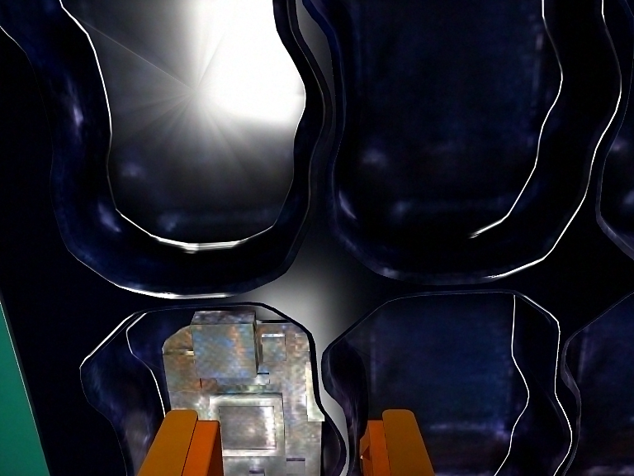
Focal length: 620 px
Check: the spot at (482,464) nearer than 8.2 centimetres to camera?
no
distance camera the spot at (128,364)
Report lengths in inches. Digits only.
6.0
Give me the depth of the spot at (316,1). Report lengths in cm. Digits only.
11.3
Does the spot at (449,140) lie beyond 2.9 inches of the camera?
yes
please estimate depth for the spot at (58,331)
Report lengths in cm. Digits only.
13.0
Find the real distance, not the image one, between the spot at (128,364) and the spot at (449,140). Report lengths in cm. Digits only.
9.3
